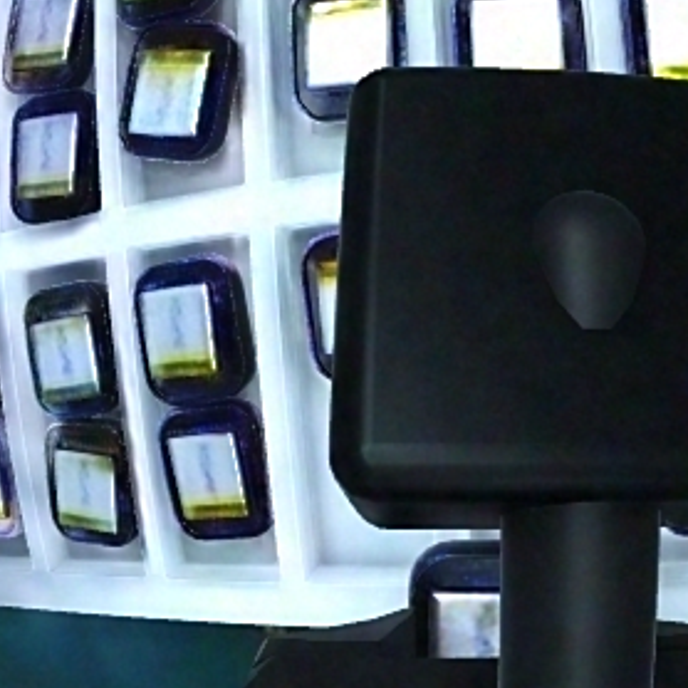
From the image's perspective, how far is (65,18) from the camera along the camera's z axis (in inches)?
9.53

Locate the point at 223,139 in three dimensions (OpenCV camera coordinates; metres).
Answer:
(-0.040, -0.067, 0.240)

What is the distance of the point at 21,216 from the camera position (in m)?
0.257

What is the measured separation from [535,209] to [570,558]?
0.093ft

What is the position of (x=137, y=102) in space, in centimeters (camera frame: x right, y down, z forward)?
(-6.9, -8.1, 23.8)

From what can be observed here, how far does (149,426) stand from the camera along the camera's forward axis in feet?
0.835

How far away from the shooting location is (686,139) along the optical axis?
6.2 cm

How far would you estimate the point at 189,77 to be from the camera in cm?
23.2

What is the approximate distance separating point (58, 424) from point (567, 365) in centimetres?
24.0

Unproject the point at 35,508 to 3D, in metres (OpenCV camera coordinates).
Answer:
(-0.119, 0.059, 0.269)

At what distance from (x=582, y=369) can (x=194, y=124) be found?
20.3 cm

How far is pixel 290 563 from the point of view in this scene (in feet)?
0.795

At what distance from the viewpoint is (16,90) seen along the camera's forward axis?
0.826 feet

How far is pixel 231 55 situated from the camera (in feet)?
0.754

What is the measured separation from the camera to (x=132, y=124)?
23.9 centimetres
